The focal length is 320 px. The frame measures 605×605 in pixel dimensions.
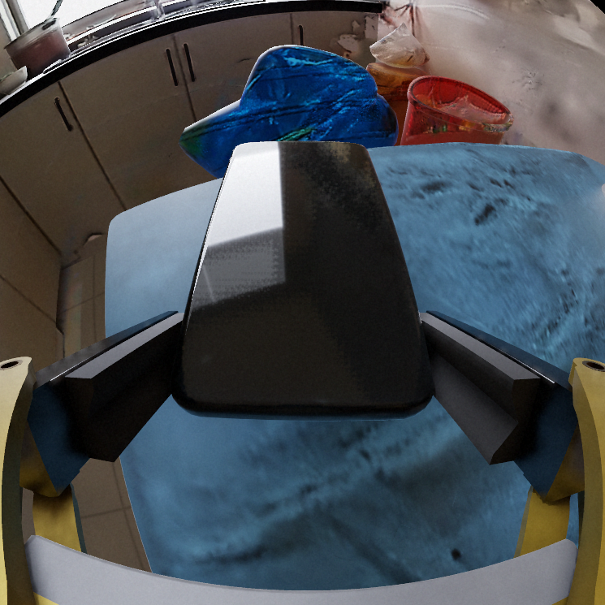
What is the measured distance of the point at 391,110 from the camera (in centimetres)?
63.4

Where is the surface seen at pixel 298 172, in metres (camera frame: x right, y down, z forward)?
(-0.002, -0.067, 0.154)

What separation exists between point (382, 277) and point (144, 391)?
8.6cm

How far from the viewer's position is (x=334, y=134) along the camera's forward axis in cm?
59.5

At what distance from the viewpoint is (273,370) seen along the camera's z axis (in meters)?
0.089

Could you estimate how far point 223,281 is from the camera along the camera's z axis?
0.109 m

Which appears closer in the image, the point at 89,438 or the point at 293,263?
the point at 89,438

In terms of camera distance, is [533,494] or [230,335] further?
[230,335]

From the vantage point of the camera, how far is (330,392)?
0.085 metres

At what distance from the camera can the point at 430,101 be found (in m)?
0.636

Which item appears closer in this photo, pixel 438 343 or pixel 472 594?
pixel 472 594

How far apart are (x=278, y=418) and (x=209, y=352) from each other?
29 millimetres

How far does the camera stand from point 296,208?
0.135 m

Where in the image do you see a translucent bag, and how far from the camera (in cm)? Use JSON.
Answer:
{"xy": [398, 54], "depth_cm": 66.8}

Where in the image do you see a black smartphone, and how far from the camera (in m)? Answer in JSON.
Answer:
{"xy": [332, 324], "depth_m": 0.099}

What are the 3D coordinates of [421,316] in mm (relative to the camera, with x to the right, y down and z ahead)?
(43, 4, 109)

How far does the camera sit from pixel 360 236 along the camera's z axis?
0.407 feet

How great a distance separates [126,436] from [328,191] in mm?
129
